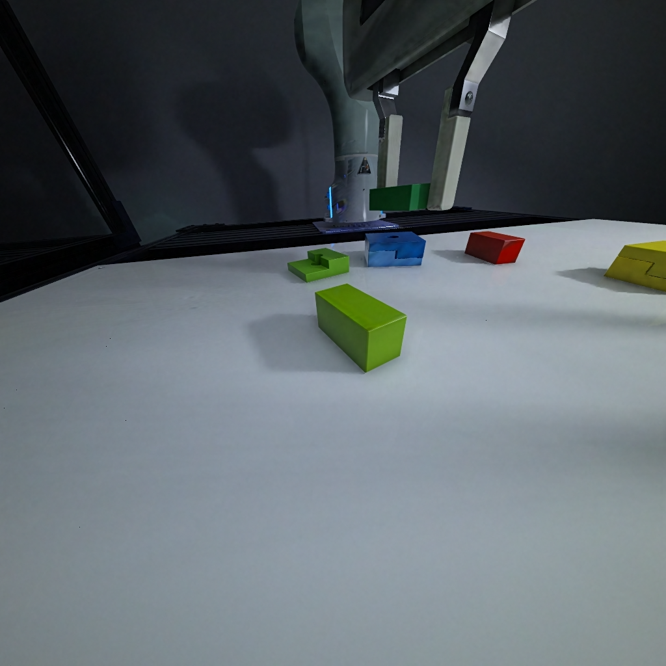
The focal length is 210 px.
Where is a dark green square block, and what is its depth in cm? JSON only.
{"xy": [399, 198], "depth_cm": 19.7}
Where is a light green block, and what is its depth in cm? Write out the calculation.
Pixel: (321, 262)
Edge pixels: (290, 271), (349, 256)
Size in the image = √((349 - 290)² + (271 - 256)²) = 61 px
Physical size ≈ 7.9 cm
Depth = focal length × physical size / size in the image = 210 × 7.9 / 61 = 27.2 cm
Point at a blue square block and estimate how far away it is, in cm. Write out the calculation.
Pixel: (402, 247)
Edge pixels: (366, 246), (425, 244)
Size in the image = √((425 - 366)² + (246 - 244)²) = 59 px
Physical size ≈ 7.1 cm
Depth = focal length × physical size / size in the image = 210 × 7.1 / 59 = 25.3 cm
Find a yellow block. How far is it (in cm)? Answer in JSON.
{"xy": [642, 250], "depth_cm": 18.9}
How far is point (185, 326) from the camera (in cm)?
17.2
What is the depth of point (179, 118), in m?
0.803
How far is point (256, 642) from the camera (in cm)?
4.9
